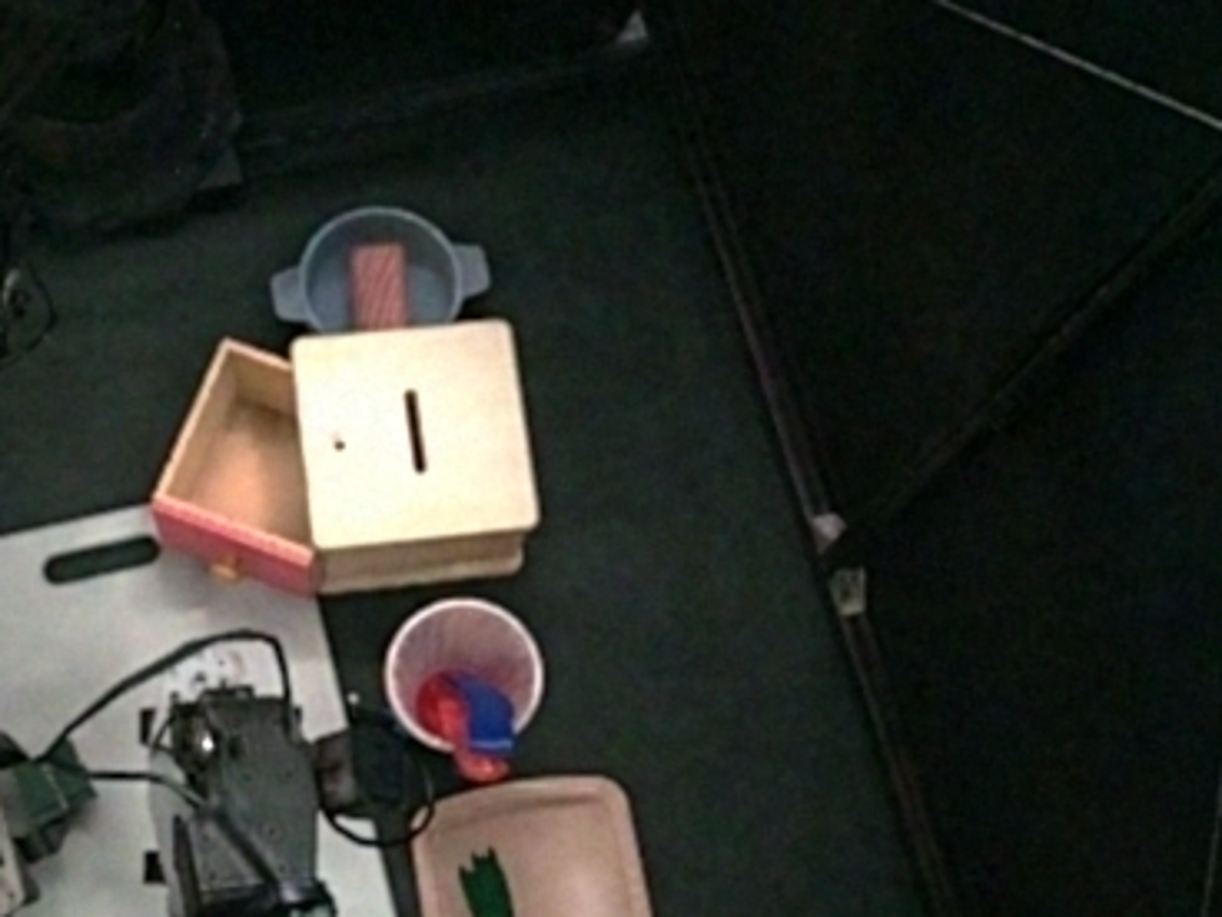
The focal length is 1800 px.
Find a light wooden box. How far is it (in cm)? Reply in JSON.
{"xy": [390, 403], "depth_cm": 118.8}
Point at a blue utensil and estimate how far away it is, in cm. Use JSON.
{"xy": [483, 725], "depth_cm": 109.3}
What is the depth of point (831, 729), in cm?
127.2
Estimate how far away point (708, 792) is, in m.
1.251
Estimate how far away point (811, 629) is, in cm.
129.2
